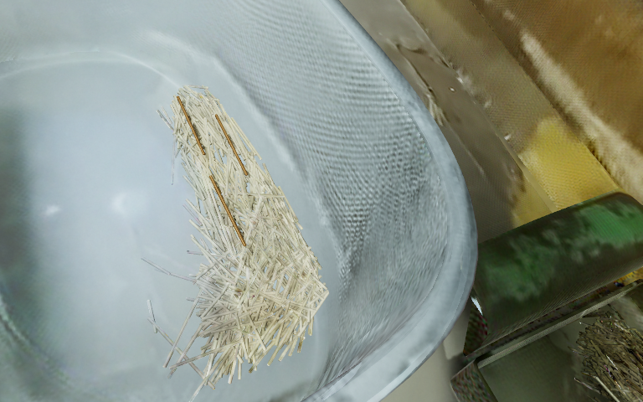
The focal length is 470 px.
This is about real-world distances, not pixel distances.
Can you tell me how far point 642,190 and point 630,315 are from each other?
0.045m

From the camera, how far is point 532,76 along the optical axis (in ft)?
0.656

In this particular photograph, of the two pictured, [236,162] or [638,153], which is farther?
[638,153]

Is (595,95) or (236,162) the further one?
(595,95)

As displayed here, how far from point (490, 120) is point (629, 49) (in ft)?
0.207

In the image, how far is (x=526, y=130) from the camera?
203mm

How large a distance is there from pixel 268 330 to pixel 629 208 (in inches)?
4.89

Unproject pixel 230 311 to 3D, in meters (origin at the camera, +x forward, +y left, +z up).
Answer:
(0.117, 0.023, -0.028)

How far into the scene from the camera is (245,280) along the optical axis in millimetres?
122

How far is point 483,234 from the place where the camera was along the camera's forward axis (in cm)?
17.6

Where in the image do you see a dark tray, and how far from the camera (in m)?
[509,296], 0.123 m

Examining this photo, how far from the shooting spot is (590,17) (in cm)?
17.5

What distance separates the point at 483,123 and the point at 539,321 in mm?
95

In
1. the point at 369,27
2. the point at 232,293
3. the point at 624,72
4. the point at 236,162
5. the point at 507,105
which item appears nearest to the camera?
the point at 232,293

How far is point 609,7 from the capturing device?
0.169 metres

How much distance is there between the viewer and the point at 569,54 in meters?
0.184

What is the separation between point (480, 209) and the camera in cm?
18.3

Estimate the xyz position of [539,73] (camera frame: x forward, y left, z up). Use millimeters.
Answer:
(197, -92, 54)
